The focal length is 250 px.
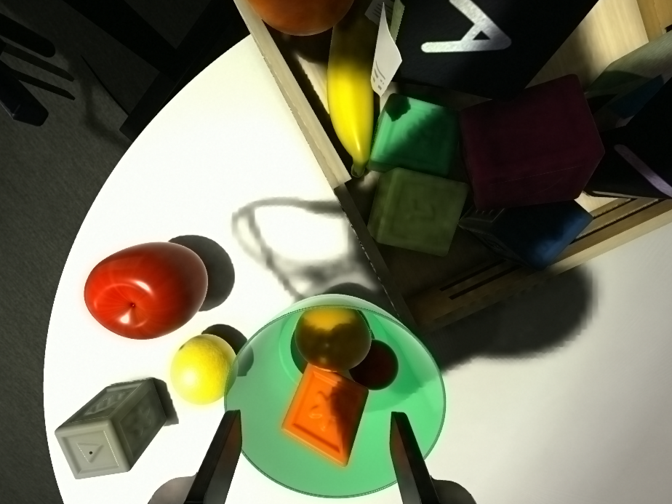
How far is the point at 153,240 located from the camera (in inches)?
9.11

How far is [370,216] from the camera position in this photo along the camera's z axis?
8.67 inches

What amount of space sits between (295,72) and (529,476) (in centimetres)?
47.5

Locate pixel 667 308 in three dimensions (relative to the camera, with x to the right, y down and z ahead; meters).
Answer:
(0.313, 0.051, 0.258)

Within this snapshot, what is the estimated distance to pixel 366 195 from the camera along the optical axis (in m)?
0.22

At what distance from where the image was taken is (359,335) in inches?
7.28

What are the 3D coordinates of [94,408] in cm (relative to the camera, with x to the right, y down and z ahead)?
(-22.8, 14.6, 23.2)

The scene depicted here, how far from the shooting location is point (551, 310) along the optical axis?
25.6cm

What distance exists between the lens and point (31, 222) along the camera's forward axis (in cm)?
94.1

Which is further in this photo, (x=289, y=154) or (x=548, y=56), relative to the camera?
(x=289, y=154)

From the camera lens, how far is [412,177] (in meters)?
0.17

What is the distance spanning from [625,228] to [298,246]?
0.812 ft

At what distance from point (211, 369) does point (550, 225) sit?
282 millimetres

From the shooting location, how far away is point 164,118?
20.8 centimetres

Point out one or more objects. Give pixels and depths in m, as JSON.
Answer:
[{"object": "yellow green cube", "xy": [430, 224], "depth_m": 0.178}, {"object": "gray cube", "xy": [121, 436], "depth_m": 0.220}, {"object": "magenta cube", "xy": [555, 133], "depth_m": 0.132}, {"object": "orange block", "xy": [338, 413], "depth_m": 0.189}, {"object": "red apple", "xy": [133, 297], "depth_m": 0.171}]

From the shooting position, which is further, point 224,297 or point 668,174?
point 224,297

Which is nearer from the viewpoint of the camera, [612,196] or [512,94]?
[512,94]

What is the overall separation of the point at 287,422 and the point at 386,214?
165mm
